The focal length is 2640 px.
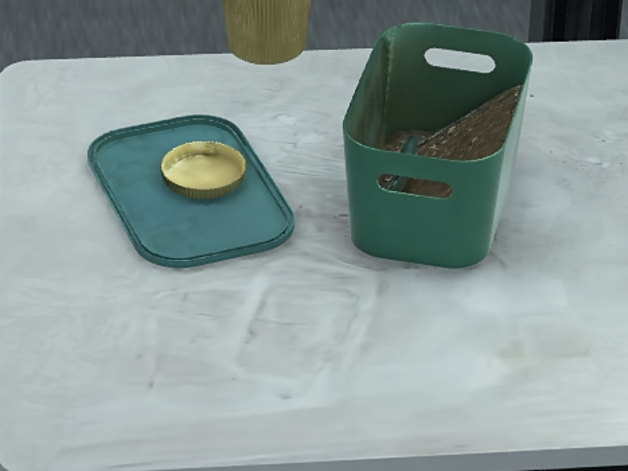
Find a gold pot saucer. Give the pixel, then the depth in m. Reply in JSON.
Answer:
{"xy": [209, 179], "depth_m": 2.831}

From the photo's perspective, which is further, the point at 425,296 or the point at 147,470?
the point at 425,296

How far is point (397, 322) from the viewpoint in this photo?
2644mm

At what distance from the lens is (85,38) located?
4.402 m

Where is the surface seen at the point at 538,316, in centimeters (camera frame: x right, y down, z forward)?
(22.6, 8.2, 265.4)

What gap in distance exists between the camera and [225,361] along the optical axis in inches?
101.96

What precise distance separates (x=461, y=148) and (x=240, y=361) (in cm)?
35.5

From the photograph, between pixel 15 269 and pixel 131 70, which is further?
pixel 131 70

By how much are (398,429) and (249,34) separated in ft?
1.446

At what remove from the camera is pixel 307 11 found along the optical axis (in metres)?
2.674

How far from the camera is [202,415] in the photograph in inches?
99.34

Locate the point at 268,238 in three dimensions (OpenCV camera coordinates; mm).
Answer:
(-48, 3, 2751)

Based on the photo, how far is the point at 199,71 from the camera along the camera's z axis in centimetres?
301.4

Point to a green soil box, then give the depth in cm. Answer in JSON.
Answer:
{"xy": [469, 221], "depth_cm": 267.0}

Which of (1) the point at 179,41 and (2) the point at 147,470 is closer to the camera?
(2) the point at 147,470

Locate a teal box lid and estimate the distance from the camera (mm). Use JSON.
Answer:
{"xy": [160, 241], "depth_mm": 2744}

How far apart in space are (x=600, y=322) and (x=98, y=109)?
647 millimetres

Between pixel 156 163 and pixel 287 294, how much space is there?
0.268 metres

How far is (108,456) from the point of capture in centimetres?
247.3

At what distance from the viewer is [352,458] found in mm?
2476
